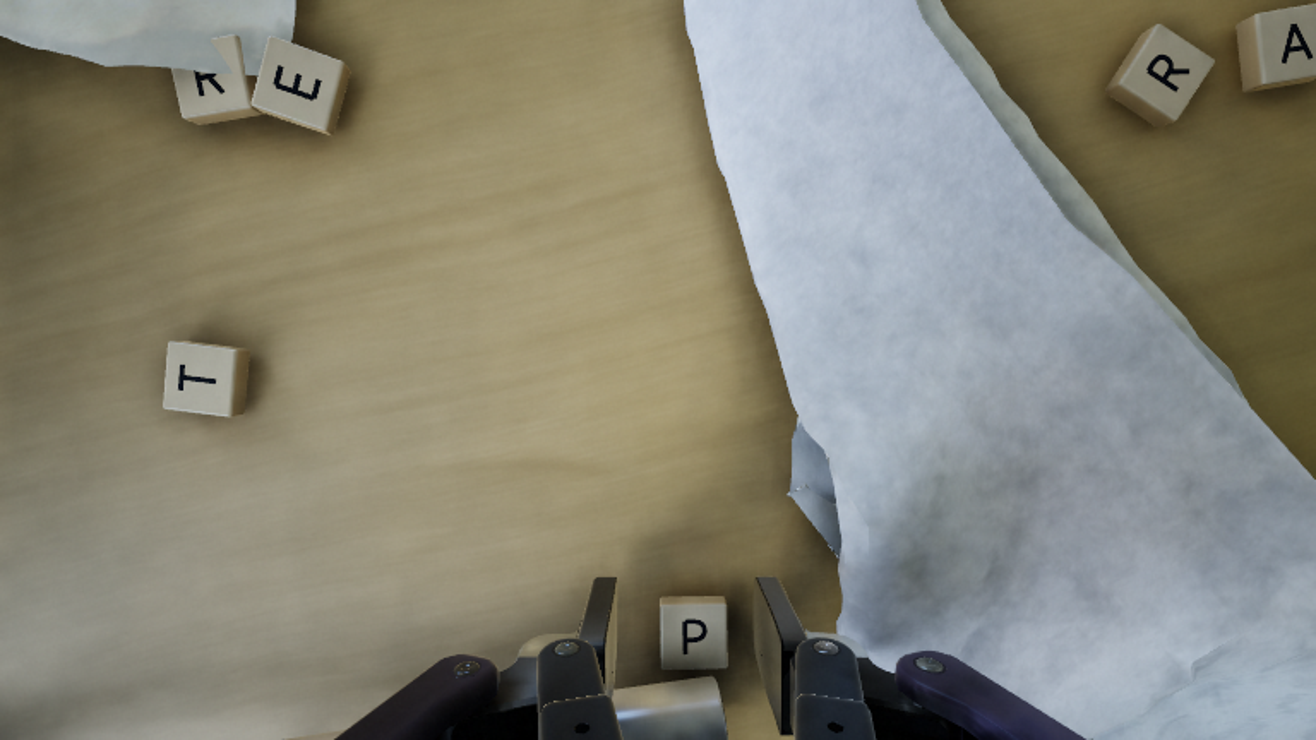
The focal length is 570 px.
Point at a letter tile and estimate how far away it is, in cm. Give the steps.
Position in the image: (701, 643)
Edges: (693, 596), (693, 669)
Apparent size = 669 - 596 = 73 px
True size ≈ 2.0 cm
Distance from the camera = focal length × true size / apparent size = 570 × 2.0 / 73 = 15.6 cm
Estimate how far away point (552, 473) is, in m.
0.17
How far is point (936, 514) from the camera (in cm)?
12.7
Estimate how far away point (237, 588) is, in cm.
16.8
